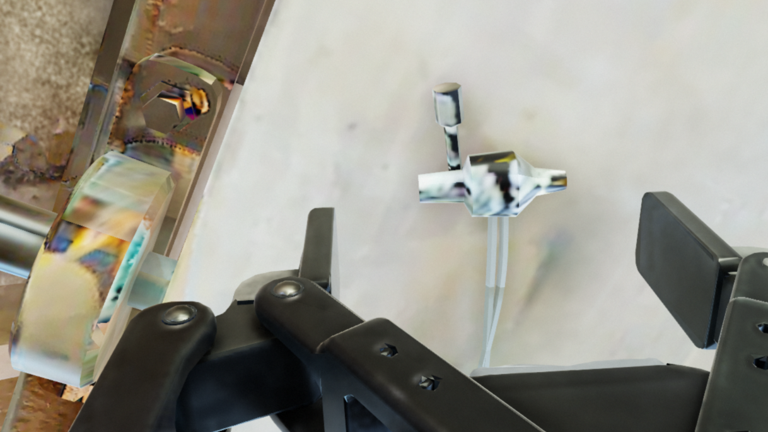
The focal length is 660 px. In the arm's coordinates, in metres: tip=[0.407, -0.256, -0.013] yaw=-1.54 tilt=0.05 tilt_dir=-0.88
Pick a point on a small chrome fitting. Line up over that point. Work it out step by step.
Small chrome fitting: at (490, 173)
Going straight down, the gripper lands at: (441, 140)
Offset right in the picture ≈ 0.014 m
Offset up in the picture ≈ -0.006 m
Picture right, in the arm's axes = (cos(yaw), sin(yaw)) = (cos(-1.54), sin(-1.54)) = (0.031, -1.000)
Picture up, in the arm's axes = (-sin(yaw), cos(yaw)) = (1.000, 0.031)
Move = offset right × picture right + offset up × picture up = 0.014 × (0.031, -1.000) + (-0.006) × (1.000, 0.031) = (-0.006, -0.014) m
Target = tip + move = (0.407, -0.256) + (-0.006, -0.014) = (0.401, -0.270) m
Distance to move = √((-0.006)² + (-0.014)²) = 0.015 m
Lined up before moving (within 0.02 m)? 0.015 < 0.02, so yes
